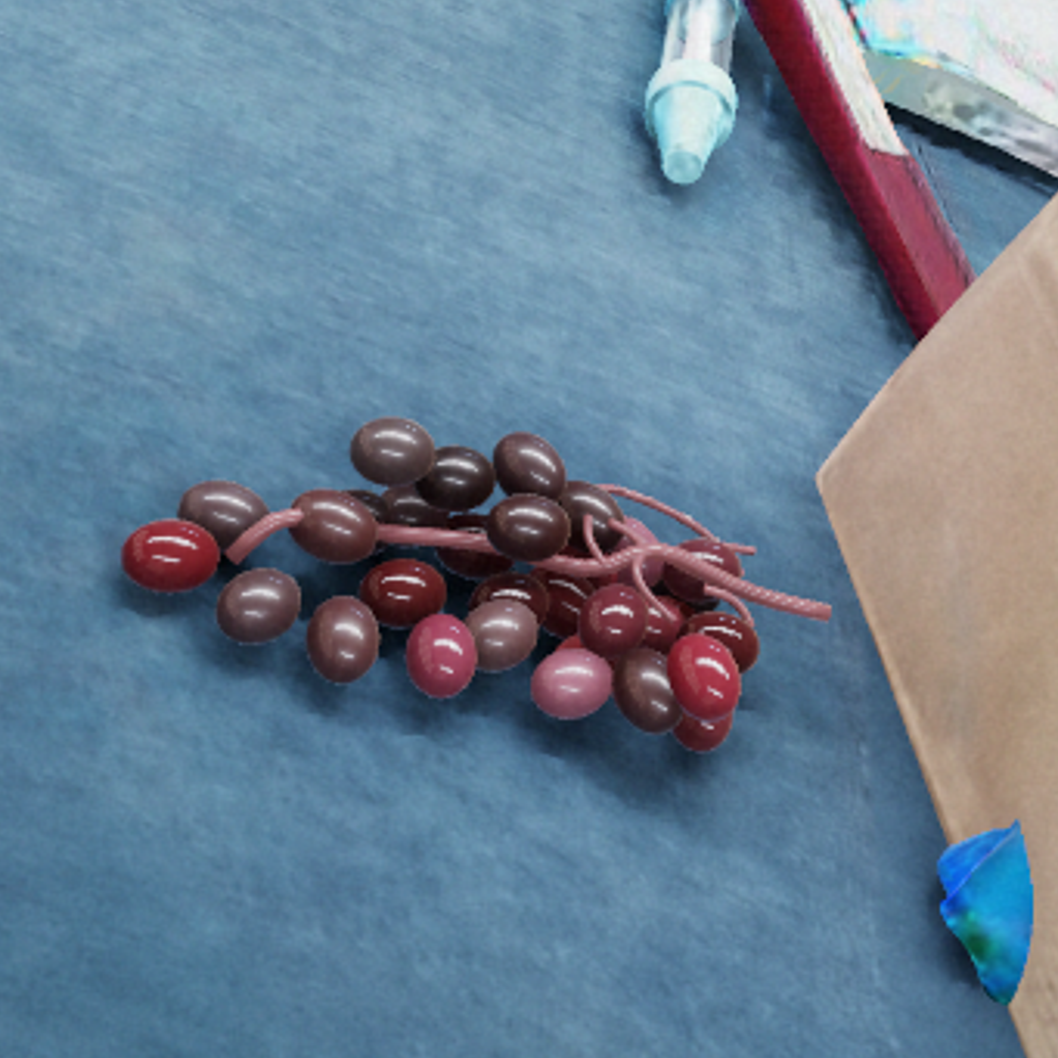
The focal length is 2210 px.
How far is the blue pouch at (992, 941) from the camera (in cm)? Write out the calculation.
Actual size: about 4.1 cm
Edges: (977, 834), (1001, 1001)
Size in pixels = sqrt((1001 - 977)^2 + (1001 - 834)^2) = 169 px
Distance = focal length * actual size / size in pixels = 2210 * 4.1 / 169 = 53.6 cm
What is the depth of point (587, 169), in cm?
71.8
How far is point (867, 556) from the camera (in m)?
0.630
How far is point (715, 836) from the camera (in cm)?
53.7
